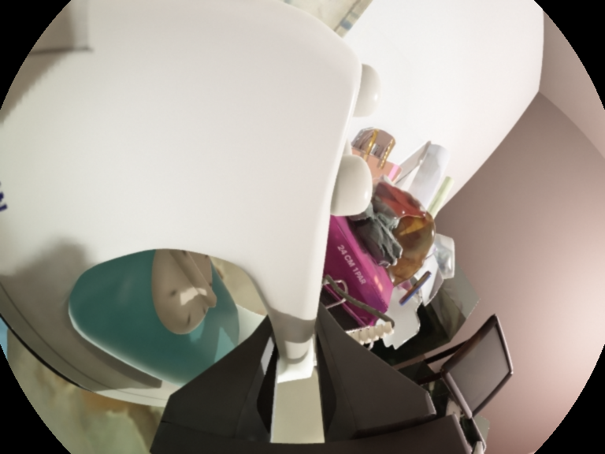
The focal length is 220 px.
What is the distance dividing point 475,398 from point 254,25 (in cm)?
143.4

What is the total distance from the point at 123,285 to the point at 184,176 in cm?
4.1

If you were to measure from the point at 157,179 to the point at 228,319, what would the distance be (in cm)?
11.0

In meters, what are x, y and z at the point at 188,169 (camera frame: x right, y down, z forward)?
(-0.018, -0.009, 0.031)

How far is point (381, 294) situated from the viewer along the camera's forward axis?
1.363 ft

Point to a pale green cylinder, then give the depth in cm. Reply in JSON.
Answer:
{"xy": [439, 198], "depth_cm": 74.9}

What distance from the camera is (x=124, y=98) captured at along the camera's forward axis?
0.02 m

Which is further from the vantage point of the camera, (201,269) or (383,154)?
(383,154)

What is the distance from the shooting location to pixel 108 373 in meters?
0.05

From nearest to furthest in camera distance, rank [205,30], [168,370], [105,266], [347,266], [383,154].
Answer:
[205,30] → [105,266] → [168,370] → [347,266] → [383,154]

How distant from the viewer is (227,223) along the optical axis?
0.04 meters

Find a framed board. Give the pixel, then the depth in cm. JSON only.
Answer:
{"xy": [465, 371], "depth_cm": 67.7}

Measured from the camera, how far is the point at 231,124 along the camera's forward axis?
0.092 feet

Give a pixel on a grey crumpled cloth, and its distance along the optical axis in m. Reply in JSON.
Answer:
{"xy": [380, 247], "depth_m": 0.411}

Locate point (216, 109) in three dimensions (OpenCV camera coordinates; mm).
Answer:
(-12, -16, 26)

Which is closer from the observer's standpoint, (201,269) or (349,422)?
(349,422)

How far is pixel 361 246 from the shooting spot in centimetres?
44.7

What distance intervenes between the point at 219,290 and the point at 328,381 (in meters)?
0.07

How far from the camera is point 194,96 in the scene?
25 mm

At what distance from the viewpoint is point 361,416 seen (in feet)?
0.11
